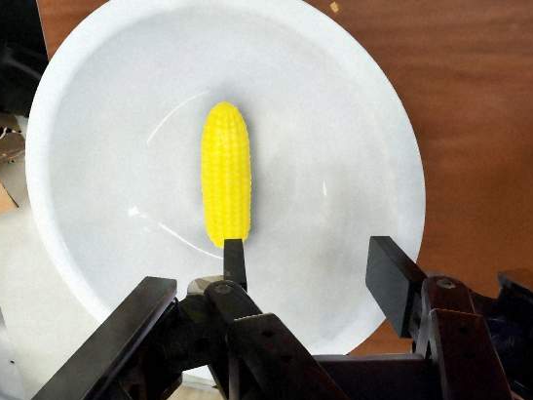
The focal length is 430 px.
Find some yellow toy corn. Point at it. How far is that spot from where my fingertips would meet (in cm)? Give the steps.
Where the fingertips would meet: at (303, 256), depth: about 17.3 cm
Yellow toy corn: at (228, 158), depth: about 24.4 cm
Ahead = object depth - fingertip depth = 24.4 - 17.3 = 7.1 cm
Right of the fingertips: about -3.0 cm
Down from the fingertips: about -5.2 cm
Total distance = sqrt(ahead^2 + right^2 + down^2) = sqrt(7.1^2 + (-3.0)^2 + (-5.2)^2) = 9.3 cm
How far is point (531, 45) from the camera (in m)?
0.209
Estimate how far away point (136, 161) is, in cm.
28.4
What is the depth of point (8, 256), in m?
1.469
